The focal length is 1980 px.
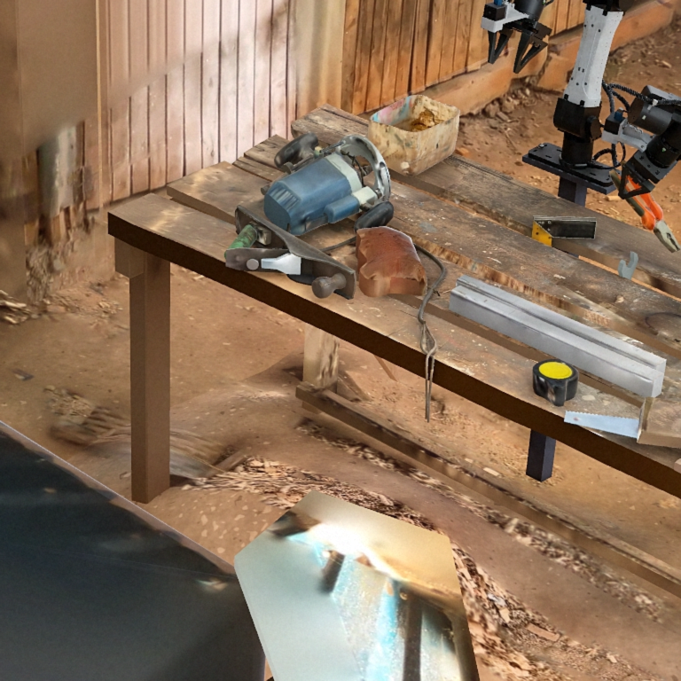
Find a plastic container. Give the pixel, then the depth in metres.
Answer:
(416, 136), 3.923 metres

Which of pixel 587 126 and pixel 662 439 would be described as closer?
pixel 662 439

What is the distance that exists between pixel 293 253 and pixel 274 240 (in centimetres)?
10.8

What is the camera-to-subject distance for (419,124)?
4.116 metres

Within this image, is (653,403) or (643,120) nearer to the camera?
(653,403)

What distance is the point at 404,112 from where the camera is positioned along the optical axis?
408.0 centimetres

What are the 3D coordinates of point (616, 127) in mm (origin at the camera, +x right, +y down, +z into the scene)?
(497, -384, 3553)

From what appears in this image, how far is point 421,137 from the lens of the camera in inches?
154.80

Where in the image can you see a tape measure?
(565, 379)

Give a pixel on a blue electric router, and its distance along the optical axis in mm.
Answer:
(309, 192), 3707 mm

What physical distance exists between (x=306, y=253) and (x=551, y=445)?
40.60 inches

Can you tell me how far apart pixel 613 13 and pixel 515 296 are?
2.259 ft

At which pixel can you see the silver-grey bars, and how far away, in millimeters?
[575,344], 3366 millimeters

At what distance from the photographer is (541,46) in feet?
12.000

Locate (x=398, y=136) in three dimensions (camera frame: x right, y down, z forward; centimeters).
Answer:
(11.6, -40.7, 393.4)

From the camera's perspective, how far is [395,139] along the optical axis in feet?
12.935

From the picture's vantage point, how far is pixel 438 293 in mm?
3567

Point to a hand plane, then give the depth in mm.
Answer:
[295, 259], 3578 mm

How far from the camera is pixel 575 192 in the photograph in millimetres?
4016

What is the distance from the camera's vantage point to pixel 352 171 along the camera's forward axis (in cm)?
374.7

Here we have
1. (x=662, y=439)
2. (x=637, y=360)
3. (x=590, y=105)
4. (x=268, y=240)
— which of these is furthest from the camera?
(x=590, y=105)

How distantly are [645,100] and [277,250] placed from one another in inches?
27.80
